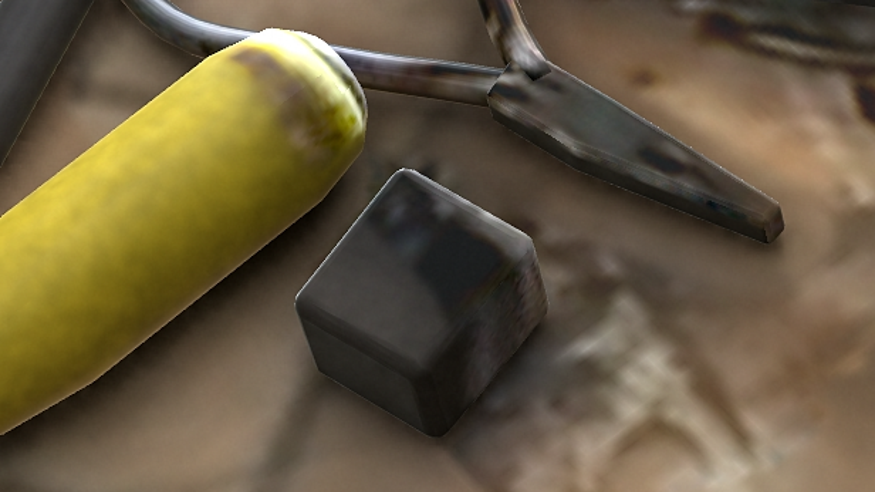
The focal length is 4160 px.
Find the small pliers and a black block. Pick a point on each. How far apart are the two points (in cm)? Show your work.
Small pliers: pixel (566, 111), depth ≈ 59.8 cm
Black block: pixel (442, 276), depth ≈ 57.4 cm
Gap across the image ≈ 3.0 cm
Depth gap = 59.8 - 57.4 = 2.4 cm
Total distance = √(gap across the image² + depth gap²) = √(3.0² + 2.4²) = 3.8 cm
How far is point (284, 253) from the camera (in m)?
0.60
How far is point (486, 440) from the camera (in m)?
0.58
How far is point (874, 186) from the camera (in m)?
0.60
